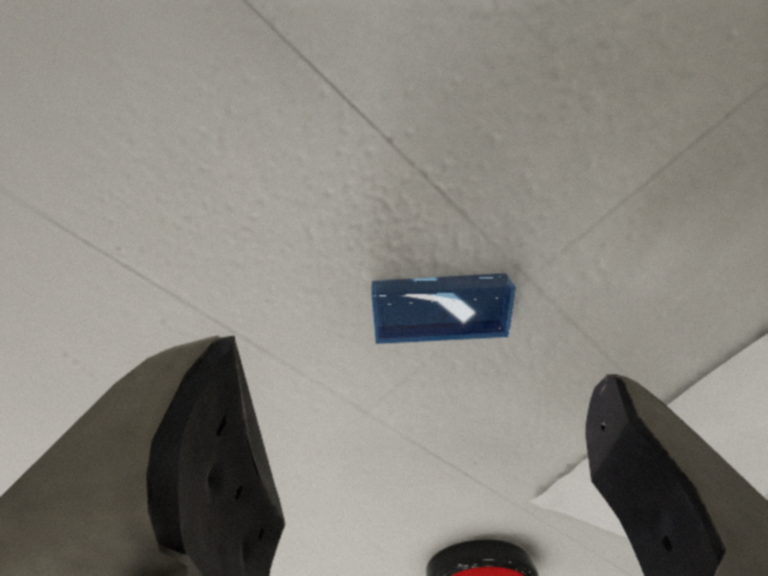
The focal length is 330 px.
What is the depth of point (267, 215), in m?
0.109
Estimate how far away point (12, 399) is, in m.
0.147
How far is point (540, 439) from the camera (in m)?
0.161
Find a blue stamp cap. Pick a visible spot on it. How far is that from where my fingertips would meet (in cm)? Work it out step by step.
Where the fingertips would meet: pixel (427, 370), depth ≈ 8.6 cm
Blue stamp cap: pixel (481, 297), depth ≈ 11.2 cm
Ahead = object depth - fingertip depth = 11.2 - 8.6 = 2.6 cm
Right of the fingertips ≈ 2.2 cm
Down from the fingertips ≈ -1.8 cm
Total distance = √(ahead² + right² + down²) = √(2.6² + 2.2² + (-1.8)²) = 3.9 cm
